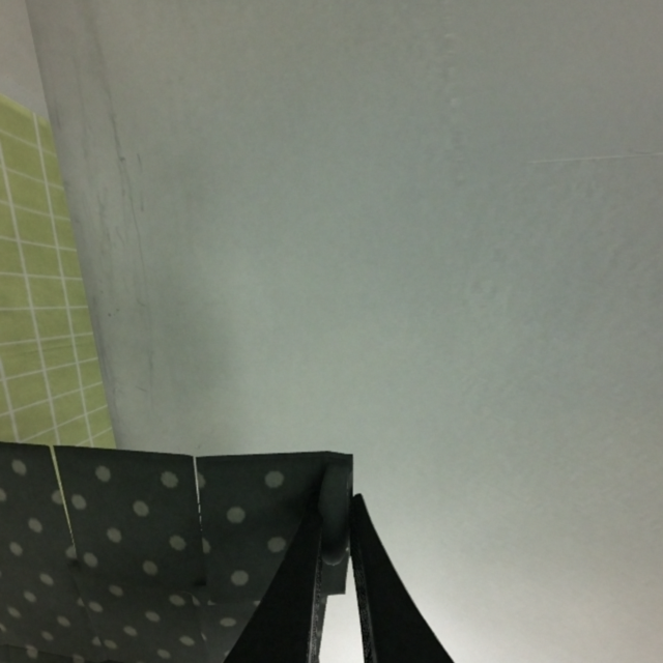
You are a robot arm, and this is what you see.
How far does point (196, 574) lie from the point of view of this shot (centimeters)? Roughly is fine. 11 cm
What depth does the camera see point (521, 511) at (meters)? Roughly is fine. 0.36 m
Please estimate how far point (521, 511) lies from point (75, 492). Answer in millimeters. 562 mm
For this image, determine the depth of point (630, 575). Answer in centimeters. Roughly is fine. 36 cm
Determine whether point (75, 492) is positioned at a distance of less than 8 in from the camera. yep
